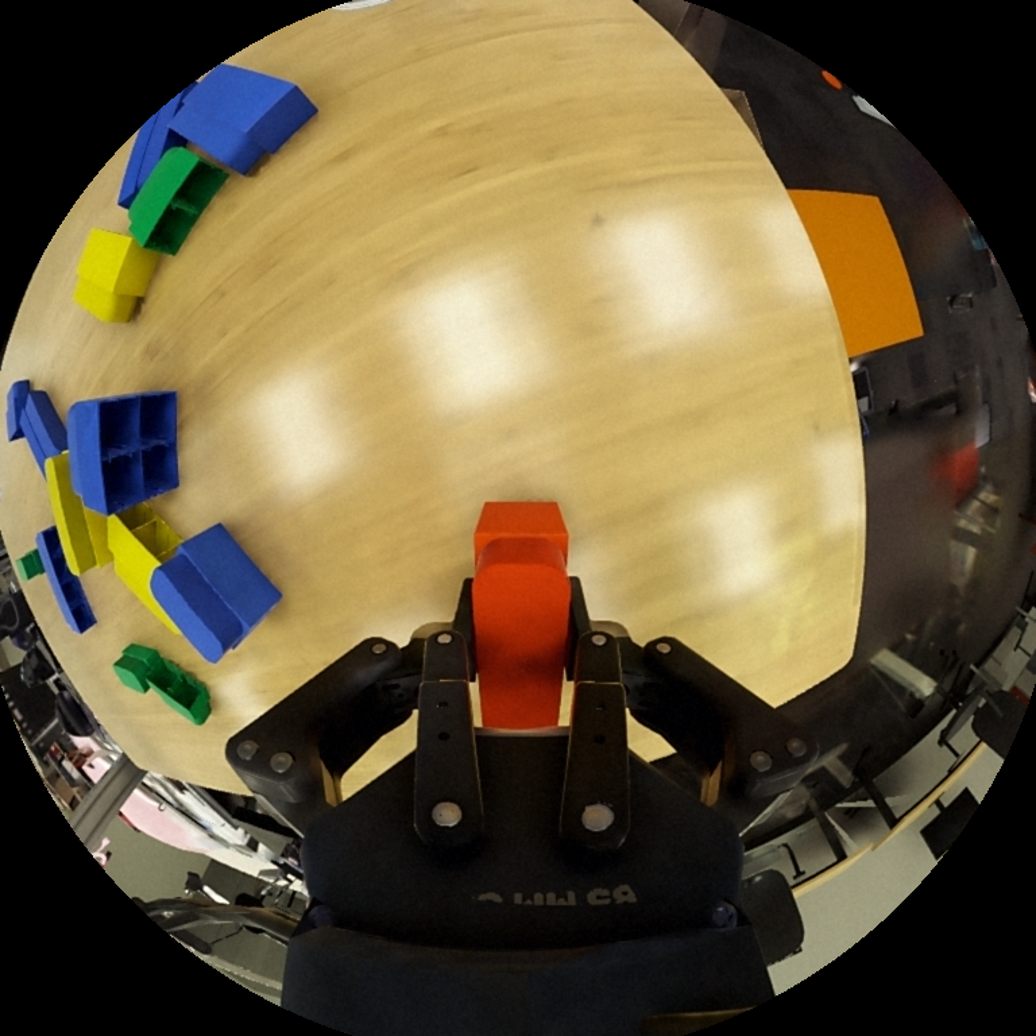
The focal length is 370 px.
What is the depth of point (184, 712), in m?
0.209
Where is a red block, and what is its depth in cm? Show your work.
Position in the image: (515, 649)
Opposite edges: (473, 615), (568, 615)
Size in pixels = 568 - 473 = 95 px
Actual size ≈ 2.8 cm
Depth = focal length × actual size / size in pixels = 370 × 2.8 / 95 = 10.9 cm
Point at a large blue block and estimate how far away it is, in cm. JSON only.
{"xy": [105, 455], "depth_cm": 11.1}
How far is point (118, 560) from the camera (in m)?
0.162
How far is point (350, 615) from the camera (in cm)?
19.8
